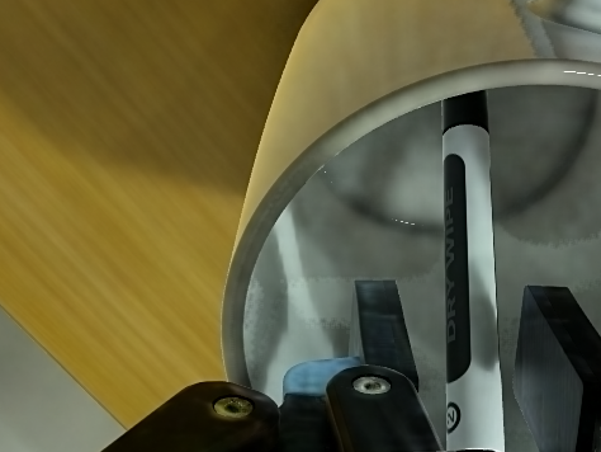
The marker located at (468, 307) is how far from the camera? Tell me briefly.
Approximately 18.6 cm.
Depth ordering question: the point at (36, 6) in front of the point at (227, 338) relative to the camera? Return a boolean.
False
Find the distance between the point at (109, 362) and the camera. Tell me briefly.
29.8 cm from the camera.
